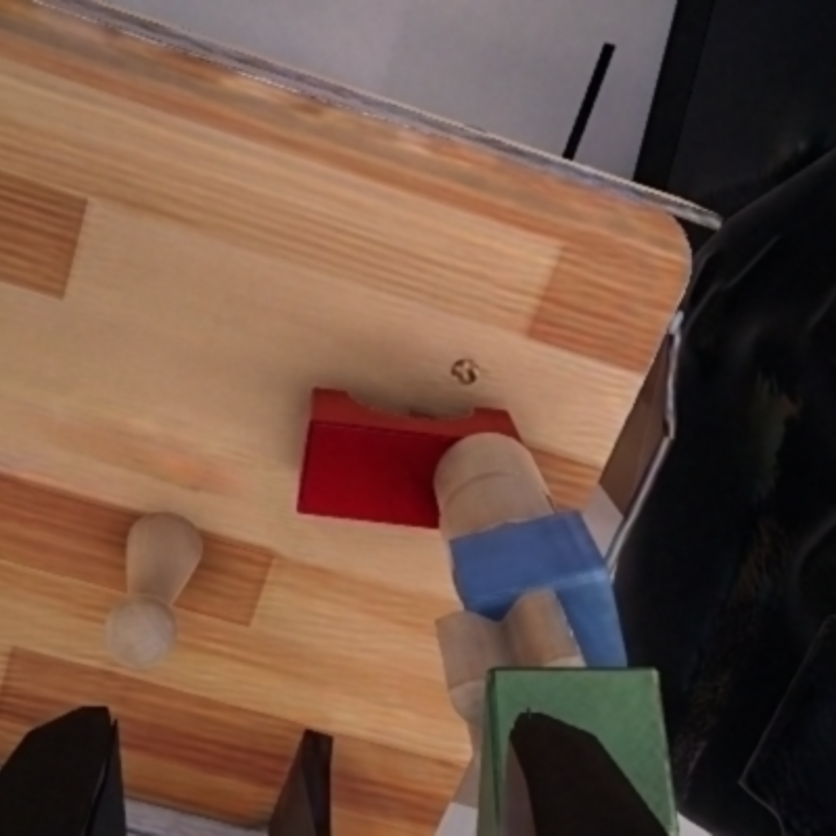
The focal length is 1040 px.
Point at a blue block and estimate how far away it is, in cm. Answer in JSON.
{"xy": [554, 556], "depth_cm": 21.5}
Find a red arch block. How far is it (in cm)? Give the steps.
Location: (385, 454)
Endpoints: (404, 526), (417, 418)
Size in pixels = √((417 − 404)² + (526 − 418)²) = 109 px
Physical size ≈ 3.1 cm
Depth = focal length × physical size ÷ size in pixels = 1040 × 3.1 ÷ 109 = 29.6 cm
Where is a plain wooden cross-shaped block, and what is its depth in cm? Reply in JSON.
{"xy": [536, 636], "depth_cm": 19.3}
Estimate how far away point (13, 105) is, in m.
0.29
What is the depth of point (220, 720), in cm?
35.9
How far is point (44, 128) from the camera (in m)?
0.29
